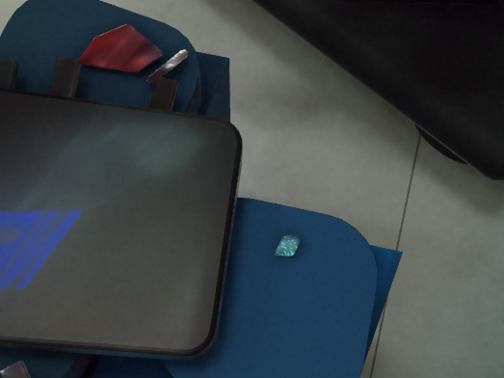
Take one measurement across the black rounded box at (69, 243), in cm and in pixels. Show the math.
True size ≈ 17.0 cm
Endpoints: (69, 59), (69, 352)
Size in the image = 352 − 59 = 293 px
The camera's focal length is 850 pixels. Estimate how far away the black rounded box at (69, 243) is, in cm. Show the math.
Distance from the camera = focal length × true size / size in the image = 850 × 17.0 / 293 = 49.3 cm
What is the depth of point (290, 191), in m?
0.847
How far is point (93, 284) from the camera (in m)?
0.450
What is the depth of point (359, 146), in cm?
85.8
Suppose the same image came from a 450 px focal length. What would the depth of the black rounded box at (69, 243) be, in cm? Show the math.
Distance from the camera = focal length × true size / size in the image = 450 × 17.0 / 293 = 26.1 cm
